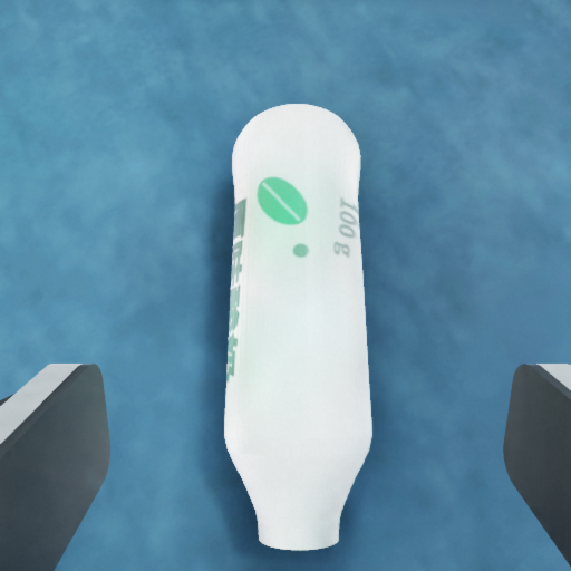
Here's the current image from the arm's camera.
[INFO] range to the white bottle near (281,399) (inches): 4
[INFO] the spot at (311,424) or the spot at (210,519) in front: spot at (311,424)
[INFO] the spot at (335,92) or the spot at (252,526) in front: spot at (252,526)
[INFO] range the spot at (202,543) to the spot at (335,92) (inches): 6
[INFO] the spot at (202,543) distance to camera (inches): 5
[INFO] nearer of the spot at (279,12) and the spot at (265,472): spot at (265,472)
